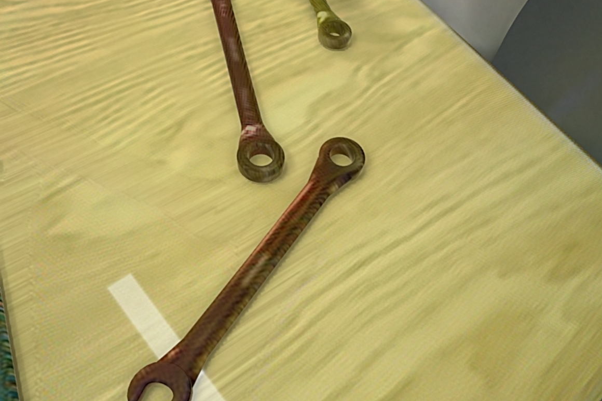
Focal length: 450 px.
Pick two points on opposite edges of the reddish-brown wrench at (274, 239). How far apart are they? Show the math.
True size ≈ 16.6 cm
Endpoints: (165, 385), (350, 139)
Size in pixels = √((350 - 165)² + (385 - 139)²) = 308 px
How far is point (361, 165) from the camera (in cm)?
26.1
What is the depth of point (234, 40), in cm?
29.1
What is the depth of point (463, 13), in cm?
33.0
